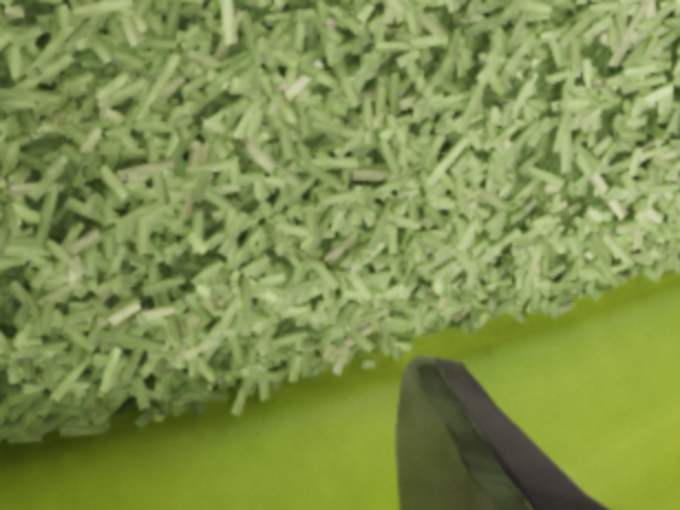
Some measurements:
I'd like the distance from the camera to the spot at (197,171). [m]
0.251 m
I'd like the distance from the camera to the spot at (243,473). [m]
0.291 m
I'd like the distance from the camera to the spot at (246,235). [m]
0.265 m
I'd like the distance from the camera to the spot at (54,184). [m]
0.242 m
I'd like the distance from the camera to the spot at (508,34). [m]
0.266 m
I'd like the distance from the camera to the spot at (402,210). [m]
0.277 m
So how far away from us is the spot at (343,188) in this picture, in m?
0.267 m
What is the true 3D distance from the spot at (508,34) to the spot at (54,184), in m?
0.087 m
